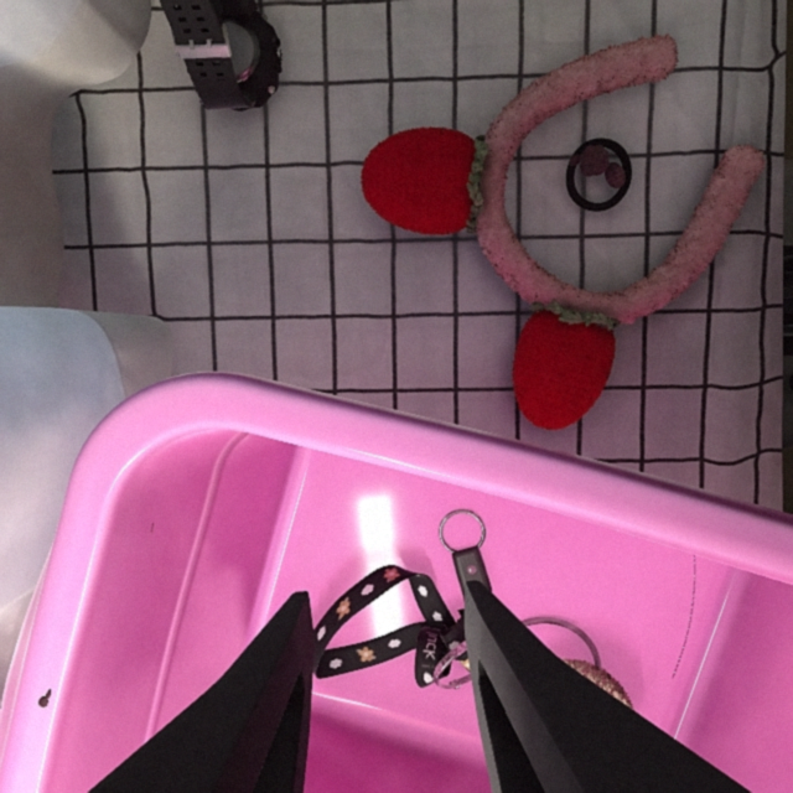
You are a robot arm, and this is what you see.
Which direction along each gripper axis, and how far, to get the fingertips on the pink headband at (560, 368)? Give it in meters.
0.102 meters right / 0.011 meters down / 0.188 meters forward
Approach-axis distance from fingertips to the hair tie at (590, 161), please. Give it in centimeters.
23.9 centimeters
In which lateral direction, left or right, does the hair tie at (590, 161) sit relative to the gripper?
right
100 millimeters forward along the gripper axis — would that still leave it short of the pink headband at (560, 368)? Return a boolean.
true
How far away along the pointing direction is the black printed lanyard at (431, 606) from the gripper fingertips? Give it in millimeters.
181 millimeters
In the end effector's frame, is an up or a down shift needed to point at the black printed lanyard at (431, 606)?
down
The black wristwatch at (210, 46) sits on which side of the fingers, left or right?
left
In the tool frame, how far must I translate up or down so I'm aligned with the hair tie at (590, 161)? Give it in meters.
0.097 meters up
